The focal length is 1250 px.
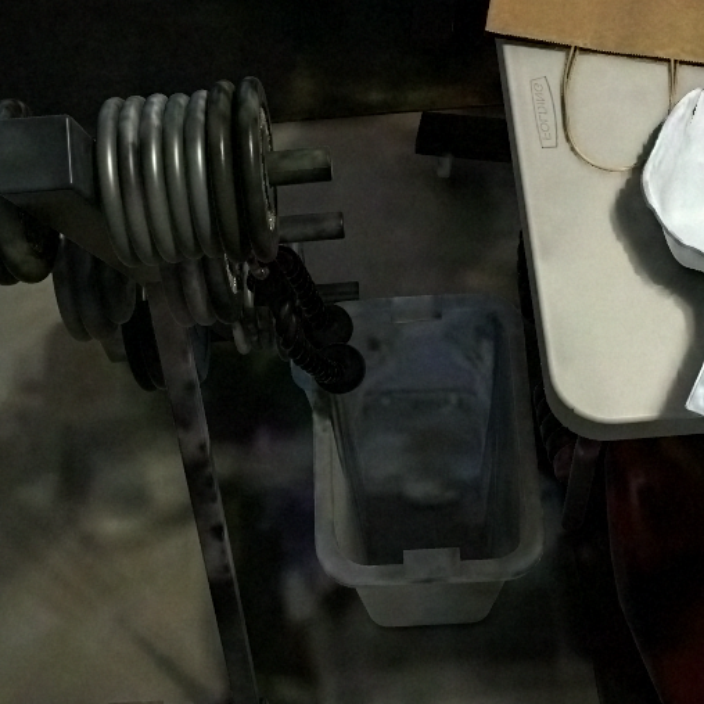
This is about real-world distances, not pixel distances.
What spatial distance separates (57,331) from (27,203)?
1.227m

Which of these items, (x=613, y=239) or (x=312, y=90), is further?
(x=312, y=90)

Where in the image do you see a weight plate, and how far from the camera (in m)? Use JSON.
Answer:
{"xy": [252, 117], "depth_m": 0.845}

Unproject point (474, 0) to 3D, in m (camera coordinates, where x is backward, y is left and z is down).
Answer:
(-2.278, -0.224, -0.640)

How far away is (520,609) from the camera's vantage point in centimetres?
179.2

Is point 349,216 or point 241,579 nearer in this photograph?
point 241,579

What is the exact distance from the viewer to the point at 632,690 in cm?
172.2

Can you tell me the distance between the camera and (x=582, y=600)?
178.3 cm

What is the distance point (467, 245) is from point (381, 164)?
21.8cm

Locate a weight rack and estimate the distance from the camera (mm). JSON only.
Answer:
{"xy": [45, 166], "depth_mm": 803}

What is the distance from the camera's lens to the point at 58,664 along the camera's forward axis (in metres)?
1.795

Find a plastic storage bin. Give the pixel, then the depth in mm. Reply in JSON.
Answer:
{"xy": [433, 514], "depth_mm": 1860}

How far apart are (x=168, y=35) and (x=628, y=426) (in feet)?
5.069

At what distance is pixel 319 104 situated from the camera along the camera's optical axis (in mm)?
2194

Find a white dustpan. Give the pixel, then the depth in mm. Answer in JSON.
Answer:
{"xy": [696, 178], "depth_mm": 1067}

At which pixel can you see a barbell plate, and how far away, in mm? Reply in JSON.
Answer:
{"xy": [132, 121], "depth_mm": 859}

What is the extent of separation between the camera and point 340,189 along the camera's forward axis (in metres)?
2.125

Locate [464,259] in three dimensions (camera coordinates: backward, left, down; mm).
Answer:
(-2050, -185, -151)

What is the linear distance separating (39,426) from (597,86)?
45.50 inches

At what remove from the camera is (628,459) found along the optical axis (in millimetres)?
1563

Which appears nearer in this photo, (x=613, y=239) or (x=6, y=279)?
(x=6, y=279)

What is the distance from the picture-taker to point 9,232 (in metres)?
0.856
